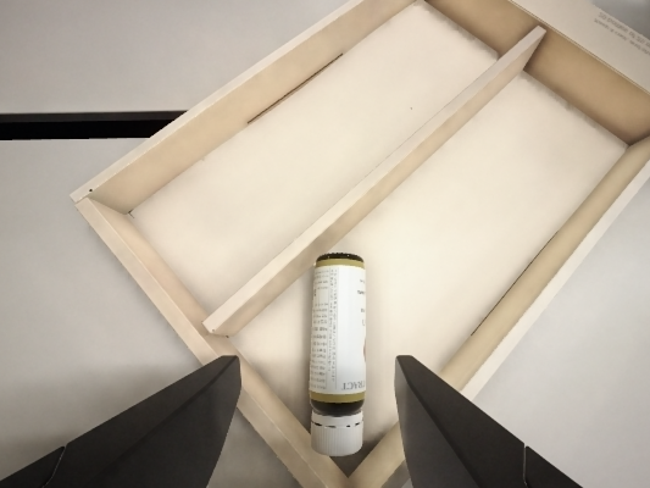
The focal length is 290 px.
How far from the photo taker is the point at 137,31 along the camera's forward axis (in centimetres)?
20.4

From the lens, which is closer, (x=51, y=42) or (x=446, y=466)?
(x=446, y=466)

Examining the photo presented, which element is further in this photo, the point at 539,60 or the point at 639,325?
the point at 539,60

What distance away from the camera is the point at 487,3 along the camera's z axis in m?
0.17

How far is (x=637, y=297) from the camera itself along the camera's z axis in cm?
14.2

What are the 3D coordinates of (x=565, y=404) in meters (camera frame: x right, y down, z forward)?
(0.114, 0.076, 0.129)

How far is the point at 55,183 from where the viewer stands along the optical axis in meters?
0.17

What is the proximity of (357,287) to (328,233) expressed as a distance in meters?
0.03

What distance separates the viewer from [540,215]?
0.508 feet

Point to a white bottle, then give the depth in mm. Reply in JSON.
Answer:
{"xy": [333, 360], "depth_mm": 115}

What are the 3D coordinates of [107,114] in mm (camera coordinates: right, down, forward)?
(-132, -79, 188)

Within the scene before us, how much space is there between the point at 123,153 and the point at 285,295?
0.13 meters

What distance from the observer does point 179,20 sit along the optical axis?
0.21 meters

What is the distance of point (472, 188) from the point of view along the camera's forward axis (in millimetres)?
161

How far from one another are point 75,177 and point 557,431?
280mm

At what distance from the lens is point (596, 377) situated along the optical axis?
0.13 m

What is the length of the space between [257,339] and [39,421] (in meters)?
0.10

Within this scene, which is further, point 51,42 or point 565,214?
point 51,42
